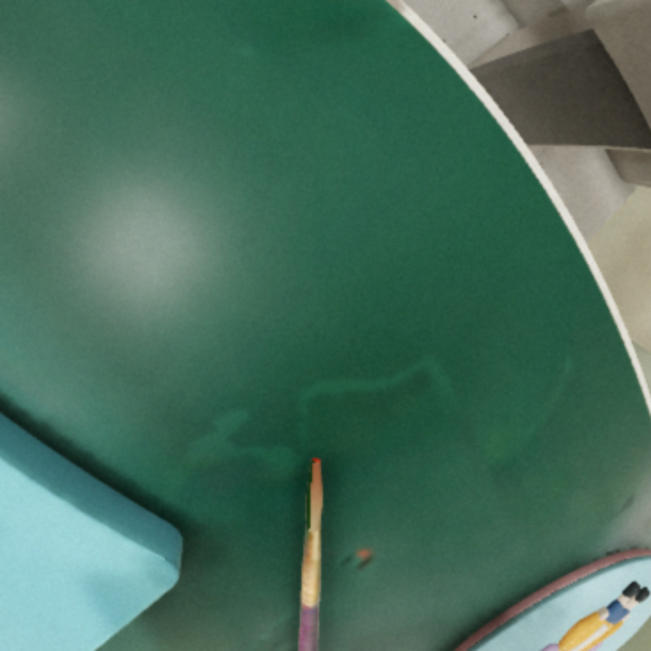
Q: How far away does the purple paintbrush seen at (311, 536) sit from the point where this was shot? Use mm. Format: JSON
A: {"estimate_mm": 67}
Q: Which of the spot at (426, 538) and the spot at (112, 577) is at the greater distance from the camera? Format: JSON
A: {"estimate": "spot at (426, 538)"}
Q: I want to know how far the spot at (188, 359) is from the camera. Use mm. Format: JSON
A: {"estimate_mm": 58}
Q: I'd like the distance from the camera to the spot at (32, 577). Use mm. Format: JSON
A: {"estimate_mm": 54}
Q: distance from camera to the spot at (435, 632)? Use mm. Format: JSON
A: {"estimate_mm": 92}
